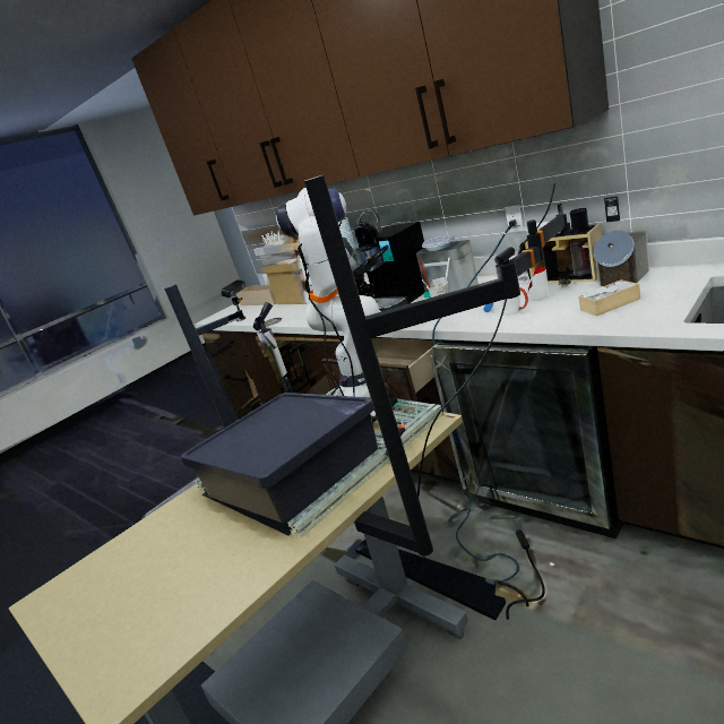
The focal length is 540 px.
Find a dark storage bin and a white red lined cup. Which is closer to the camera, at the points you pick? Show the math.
Dark storage bin: pixel (296, 464), depth ≈ 135.4 cm
White red lined cup: pixel (540, 274), depth ≈ 206.6 cm
Depths: 135.4 < 206.6
Closer: dark storage bin
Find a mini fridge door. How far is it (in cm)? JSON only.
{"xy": [507, 444], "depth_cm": 212.2}
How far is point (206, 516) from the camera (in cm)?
155.4
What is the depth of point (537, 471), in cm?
208.7
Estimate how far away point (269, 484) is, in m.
1.30
